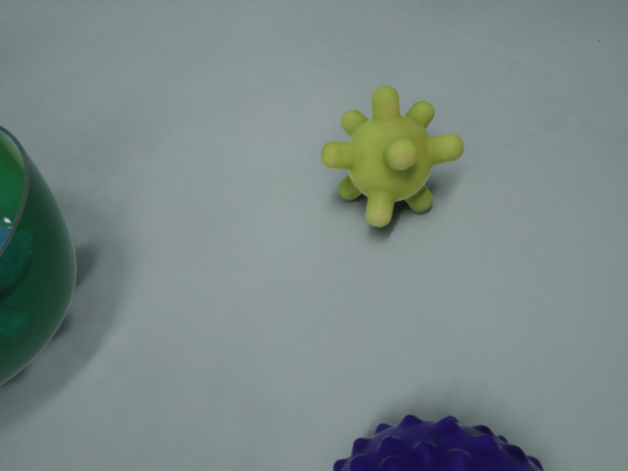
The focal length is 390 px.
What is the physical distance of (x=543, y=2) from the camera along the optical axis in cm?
34.2

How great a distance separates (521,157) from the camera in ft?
0.83

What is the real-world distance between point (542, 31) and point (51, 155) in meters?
0.41

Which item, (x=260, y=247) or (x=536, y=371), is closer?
(x=536, y=371)

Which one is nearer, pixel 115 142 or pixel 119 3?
pixel 115 142

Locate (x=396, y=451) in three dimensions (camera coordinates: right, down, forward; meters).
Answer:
(0.024, 0.064, 0.115)

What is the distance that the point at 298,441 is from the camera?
0.18m

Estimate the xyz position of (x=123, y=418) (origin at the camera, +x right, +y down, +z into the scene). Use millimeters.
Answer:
(-94, 90, 192)

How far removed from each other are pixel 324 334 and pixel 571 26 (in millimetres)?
326

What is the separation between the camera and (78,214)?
26.6cm

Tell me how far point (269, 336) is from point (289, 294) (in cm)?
2.6

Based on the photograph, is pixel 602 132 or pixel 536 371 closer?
pixel 536 371

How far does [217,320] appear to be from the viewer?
8.45 inches

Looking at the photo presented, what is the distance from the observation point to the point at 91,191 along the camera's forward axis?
0.28 meters

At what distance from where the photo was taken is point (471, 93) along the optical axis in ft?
0.95

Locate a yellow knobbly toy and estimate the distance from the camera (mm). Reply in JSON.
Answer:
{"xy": [396, 165], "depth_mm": 185}

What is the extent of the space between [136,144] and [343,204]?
0.558 ft

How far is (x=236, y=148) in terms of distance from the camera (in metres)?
0.28
